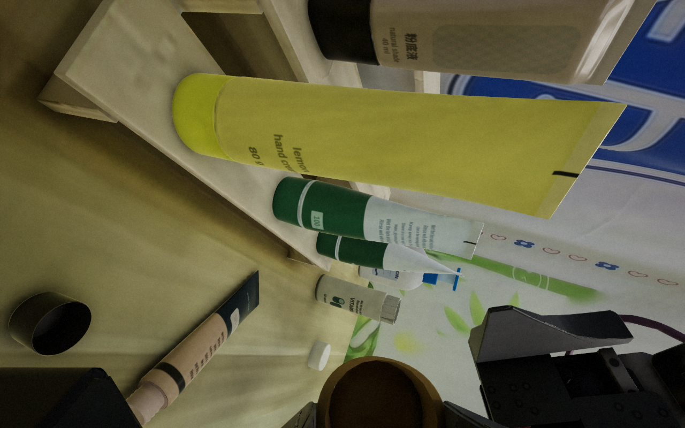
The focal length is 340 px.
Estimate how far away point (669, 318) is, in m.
0.62
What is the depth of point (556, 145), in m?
0.10
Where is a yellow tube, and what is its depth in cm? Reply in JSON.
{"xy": [486, 158], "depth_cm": 10.9}
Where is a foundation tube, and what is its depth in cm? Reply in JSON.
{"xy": [207, 336], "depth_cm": 23.8}
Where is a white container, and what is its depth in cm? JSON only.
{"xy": [373, 306], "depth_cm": 42.9}
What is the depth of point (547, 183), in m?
0.12
